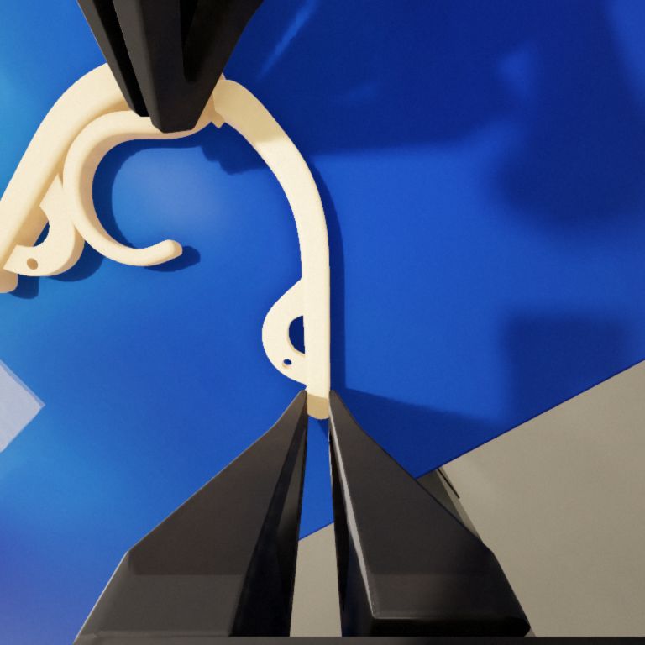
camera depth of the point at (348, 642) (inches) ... 1.0
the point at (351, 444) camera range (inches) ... 2.4
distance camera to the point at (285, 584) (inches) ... 2.6
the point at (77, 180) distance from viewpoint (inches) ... 3.4
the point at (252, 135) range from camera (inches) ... 3.2
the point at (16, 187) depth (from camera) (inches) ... 3.3
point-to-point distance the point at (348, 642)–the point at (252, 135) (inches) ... 4.6
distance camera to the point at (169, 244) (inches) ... 3.5
